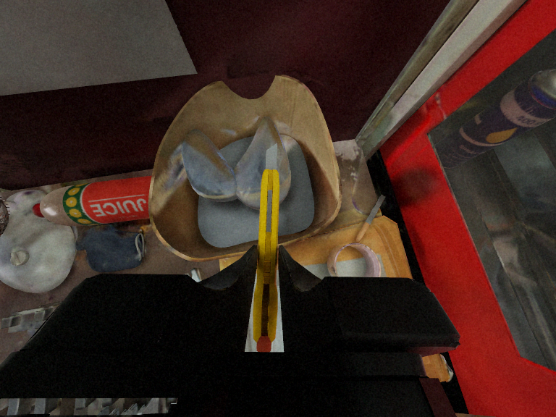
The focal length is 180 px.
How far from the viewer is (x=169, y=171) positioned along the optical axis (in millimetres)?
249

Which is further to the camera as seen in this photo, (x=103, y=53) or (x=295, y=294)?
(x=103, y=53)

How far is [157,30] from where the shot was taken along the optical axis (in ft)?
0.62

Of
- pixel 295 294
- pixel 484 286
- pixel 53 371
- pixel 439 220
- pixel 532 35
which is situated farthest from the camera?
pixel 439 220

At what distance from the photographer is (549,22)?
177 millimetres

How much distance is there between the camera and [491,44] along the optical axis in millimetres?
221

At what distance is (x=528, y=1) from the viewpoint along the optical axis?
0.616 ft

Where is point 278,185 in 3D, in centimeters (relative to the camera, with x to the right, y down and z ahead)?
(0.0, -1.9, 14.2)

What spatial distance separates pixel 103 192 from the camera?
1.077 ft

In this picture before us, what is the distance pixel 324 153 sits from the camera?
256 mm

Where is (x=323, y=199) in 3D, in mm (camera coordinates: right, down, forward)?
(74, -15, 284)

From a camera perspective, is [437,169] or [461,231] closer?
[461,231]

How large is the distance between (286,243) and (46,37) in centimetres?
33.1

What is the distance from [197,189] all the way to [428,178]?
0.41 metres

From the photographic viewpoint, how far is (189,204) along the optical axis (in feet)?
0.99

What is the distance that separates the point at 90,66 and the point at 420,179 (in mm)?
543

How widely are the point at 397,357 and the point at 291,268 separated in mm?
68
